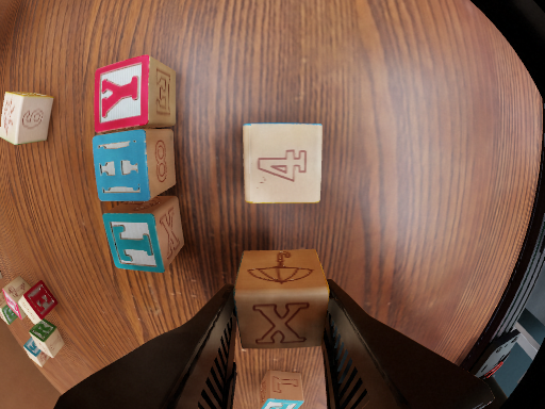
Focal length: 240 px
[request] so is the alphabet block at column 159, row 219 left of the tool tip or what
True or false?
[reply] true
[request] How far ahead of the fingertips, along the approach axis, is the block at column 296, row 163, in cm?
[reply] 1 centimetre
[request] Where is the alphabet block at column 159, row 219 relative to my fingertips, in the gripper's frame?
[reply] left: 0.053 m, up: 0.028 m, forward: 0.013 m
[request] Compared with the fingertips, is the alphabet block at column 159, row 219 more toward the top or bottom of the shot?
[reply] top
